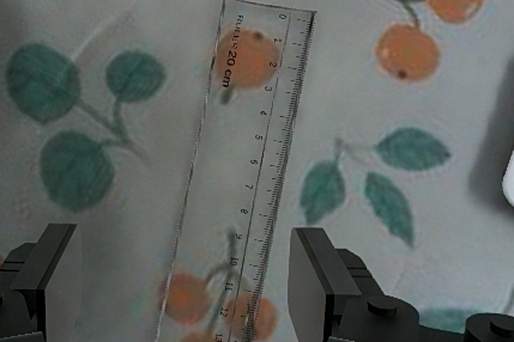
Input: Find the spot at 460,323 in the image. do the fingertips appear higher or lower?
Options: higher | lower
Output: higher
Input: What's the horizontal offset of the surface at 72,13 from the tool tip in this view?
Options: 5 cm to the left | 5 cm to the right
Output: 5 cm to the left
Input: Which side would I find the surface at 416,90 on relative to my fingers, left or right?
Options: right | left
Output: right
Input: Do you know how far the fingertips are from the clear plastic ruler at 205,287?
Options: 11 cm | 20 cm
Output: 11 cm
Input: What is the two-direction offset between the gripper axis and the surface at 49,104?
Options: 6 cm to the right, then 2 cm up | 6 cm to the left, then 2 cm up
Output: 6 cm to the left, then 2 cm up
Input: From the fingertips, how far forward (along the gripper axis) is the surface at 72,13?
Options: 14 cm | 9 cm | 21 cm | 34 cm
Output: 14 cm
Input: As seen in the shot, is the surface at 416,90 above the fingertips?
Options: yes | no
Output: yes
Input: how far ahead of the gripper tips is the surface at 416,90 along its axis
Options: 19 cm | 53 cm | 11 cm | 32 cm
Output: 11 cm
